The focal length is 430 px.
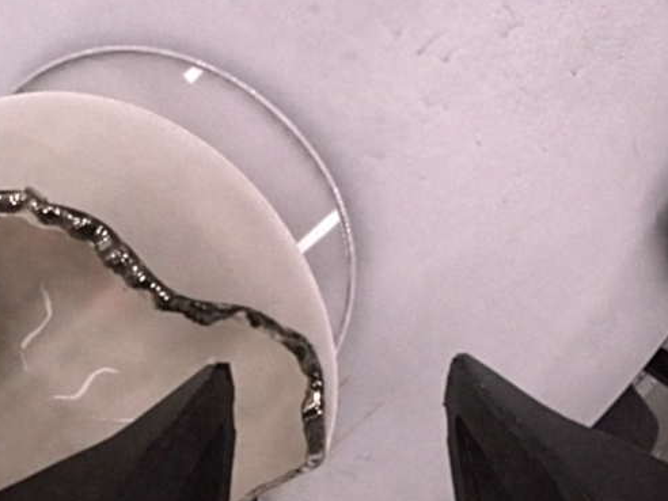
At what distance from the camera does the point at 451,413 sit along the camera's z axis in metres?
0.087

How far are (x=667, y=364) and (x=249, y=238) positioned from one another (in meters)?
0.576

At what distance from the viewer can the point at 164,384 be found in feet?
0.502

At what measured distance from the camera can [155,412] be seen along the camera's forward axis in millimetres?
67

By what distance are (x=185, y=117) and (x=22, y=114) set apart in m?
0.079

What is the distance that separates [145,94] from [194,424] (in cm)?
11.0

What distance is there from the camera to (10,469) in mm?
108

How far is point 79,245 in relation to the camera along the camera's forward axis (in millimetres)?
137

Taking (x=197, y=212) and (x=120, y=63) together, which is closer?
(x=197, y=212)

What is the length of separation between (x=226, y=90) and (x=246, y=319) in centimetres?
9.3

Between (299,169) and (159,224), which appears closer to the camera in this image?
(159,224)

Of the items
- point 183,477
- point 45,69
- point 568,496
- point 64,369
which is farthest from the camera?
point 64,369

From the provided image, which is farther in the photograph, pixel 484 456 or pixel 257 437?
pixel 257 437

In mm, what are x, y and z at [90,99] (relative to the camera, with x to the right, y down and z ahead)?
(-47, -28, 70)

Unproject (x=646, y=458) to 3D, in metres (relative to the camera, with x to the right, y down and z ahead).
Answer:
(0.039, 0.028, 0.041)

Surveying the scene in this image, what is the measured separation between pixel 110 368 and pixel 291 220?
9.2 cm

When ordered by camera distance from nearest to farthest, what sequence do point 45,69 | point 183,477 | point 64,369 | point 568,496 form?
point 568,496
point 183,477
point 45,69
point 64,369

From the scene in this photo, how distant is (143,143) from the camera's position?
6.6 centimetres

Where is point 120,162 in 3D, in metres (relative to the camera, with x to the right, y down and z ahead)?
(-0.033, -0.013, 0.060)

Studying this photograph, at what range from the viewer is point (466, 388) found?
7.7 centimetres

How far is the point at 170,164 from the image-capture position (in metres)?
0.066

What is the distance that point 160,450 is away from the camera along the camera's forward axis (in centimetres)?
5.4
